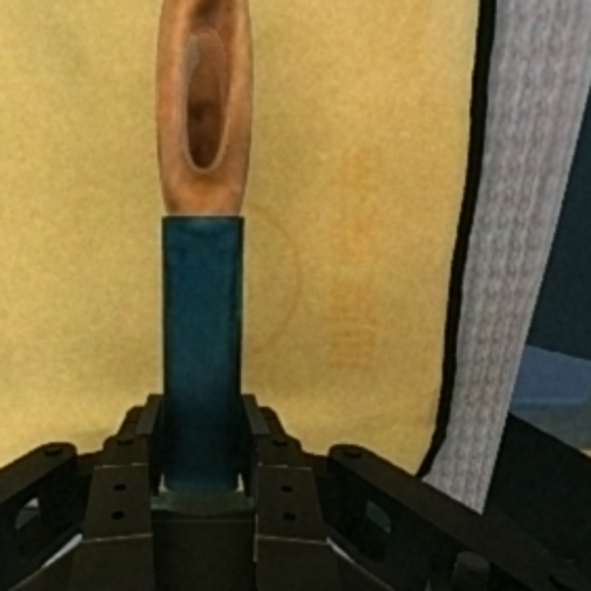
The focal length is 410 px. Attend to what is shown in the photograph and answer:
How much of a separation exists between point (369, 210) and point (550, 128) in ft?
0.276

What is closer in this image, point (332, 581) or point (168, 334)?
point (332, 581)

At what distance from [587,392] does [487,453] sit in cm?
69.1

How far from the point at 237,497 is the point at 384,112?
0.175 metres

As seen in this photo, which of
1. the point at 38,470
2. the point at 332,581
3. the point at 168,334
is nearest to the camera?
the point at 332,581

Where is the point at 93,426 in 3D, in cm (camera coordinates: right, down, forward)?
(-10.9, 7.1, 18.5)

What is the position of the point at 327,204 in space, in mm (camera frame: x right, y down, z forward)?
(8, -35, 207)

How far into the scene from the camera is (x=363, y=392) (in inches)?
8.60

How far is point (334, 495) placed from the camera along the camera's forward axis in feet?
0.338

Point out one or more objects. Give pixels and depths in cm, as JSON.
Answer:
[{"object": "lint roller", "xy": [212, 141], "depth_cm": 13.9}]

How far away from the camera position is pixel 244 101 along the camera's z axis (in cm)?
13.1

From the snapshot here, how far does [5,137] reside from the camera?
0.164 m

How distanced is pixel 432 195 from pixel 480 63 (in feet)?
0.167

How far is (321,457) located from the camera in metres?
0.113

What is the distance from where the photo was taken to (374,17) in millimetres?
203

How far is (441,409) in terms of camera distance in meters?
0.235

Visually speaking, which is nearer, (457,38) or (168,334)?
(168,334)

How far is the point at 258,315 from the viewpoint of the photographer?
20.0cm
